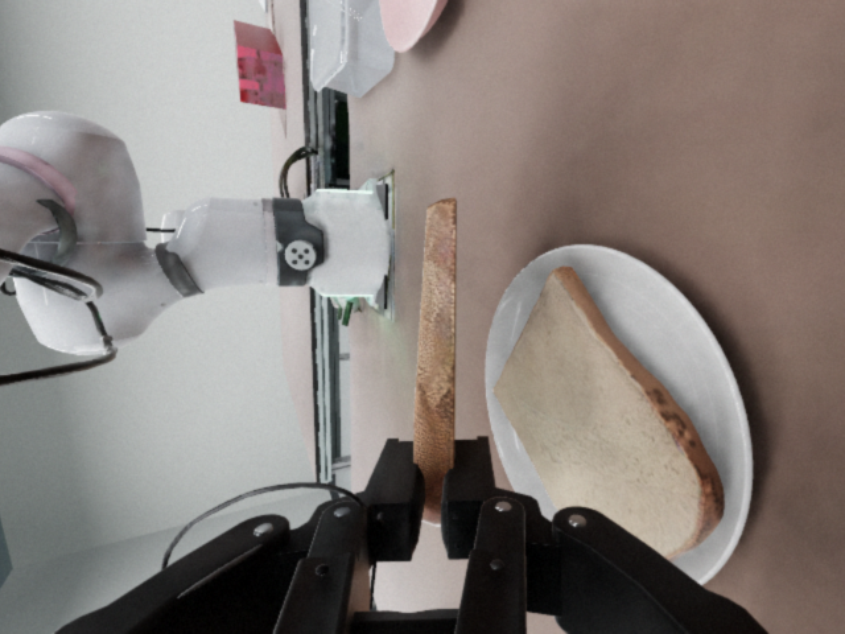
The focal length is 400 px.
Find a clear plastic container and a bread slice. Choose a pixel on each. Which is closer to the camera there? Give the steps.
Clear plastic container: at (322, 11), depth ≈ 51.7 cm
Bread slice: at (439, 291), depth ≈ 17.1 cm
Compare the depths: 17.1 < 51.7
Answer: bread slice
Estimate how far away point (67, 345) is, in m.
0.423
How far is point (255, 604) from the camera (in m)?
0.096
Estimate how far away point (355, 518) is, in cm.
10.5
